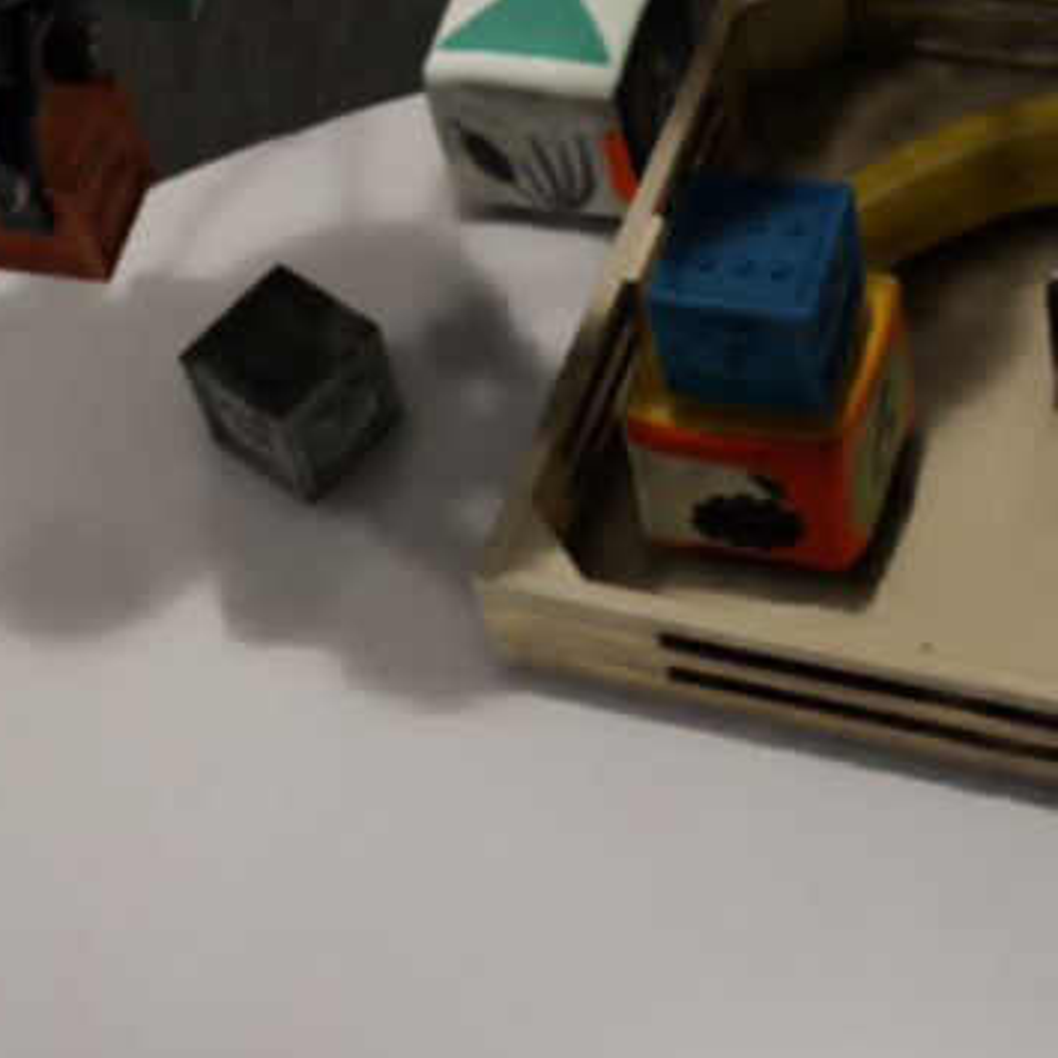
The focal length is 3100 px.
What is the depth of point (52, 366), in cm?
123.5
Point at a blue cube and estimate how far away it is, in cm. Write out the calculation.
Position in the image: (790, 273)
Endpoints: (740, 402), (771, 176)
Span in the image = √((771 − 740)² + (402 − 176)²) = 228 px
Real span ≈ 7.4 cm
Depth = focal length × real span / span in the image = 3100 × 7.4 / 228 = 100.6 cm
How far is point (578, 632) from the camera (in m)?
1.064
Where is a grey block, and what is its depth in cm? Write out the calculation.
Position in the image: (306, 348)
Endpoints: (224, 312), (365, 454)
Span in the image = √((365 − 224)² + (454 − 312)²) = 200 px
Real span ≈ 7.6 cm
Depth = focal length × real span / span in the image = 3100 × 7.6 / 200 = 117.8 cm
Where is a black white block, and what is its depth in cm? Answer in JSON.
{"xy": [596, 13], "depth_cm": 113.8}
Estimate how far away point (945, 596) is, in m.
1.063
